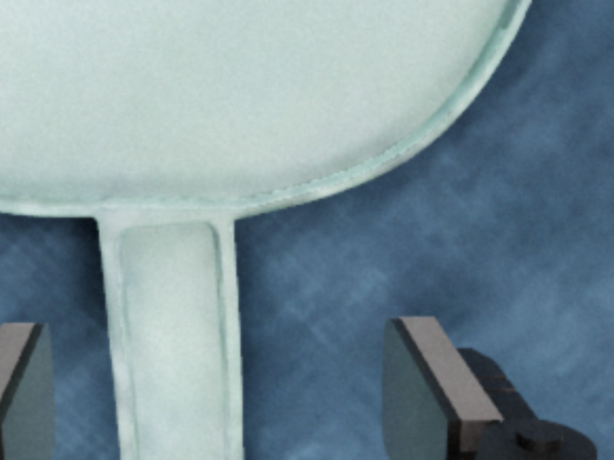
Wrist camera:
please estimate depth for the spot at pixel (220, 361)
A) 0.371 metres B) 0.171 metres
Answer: B
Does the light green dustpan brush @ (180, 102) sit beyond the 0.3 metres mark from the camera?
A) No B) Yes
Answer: A
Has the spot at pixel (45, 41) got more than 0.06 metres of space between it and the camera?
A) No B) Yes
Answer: B
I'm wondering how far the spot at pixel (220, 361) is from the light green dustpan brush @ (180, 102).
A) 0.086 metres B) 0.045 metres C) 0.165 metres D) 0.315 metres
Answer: B
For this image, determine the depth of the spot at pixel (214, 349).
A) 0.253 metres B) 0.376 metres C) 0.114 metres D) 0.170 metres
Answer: D
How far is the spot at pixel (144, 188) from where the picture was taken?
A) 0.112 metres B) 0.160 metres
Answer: B
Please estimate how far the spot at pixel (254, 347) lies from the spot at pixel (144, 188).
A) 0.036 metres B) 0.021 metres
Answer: A
